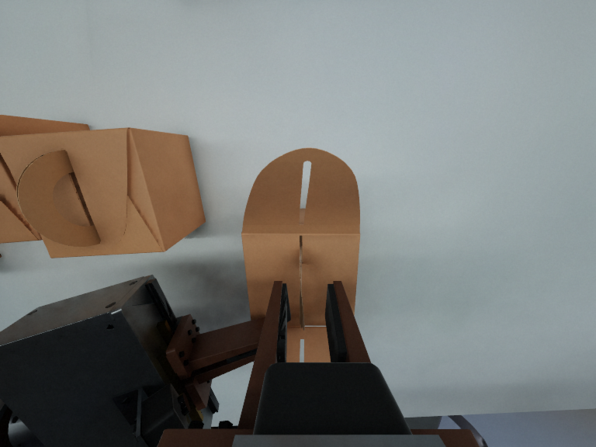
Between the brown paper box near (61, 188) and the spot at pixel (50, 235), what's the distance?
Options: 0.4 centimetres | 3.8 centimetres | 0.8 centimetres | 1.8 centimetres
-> 3.8 centimetres
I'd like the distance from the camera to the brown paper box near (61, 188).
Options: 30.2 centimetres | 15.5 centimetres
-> 15.5 centimetres
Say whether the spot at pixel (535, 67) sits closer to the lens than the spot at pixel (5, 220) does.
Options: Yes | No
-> No
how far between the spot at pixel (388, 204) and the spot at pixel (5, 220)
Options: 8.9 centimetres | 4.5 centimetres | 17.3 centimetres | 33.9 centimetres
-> 33.9 centimetres
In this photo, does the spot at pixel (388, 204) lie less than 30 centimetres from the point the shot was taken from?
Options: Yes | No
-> Yes
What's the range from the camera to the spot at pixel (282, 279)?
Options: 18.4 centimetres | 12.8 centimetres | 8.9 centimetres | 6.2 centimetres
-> 18.4 centimetres
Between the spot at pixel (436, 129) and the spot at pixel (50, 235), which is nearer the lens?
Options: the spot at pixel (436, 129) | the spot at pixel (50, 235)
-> the spot at pixel (50, 235)
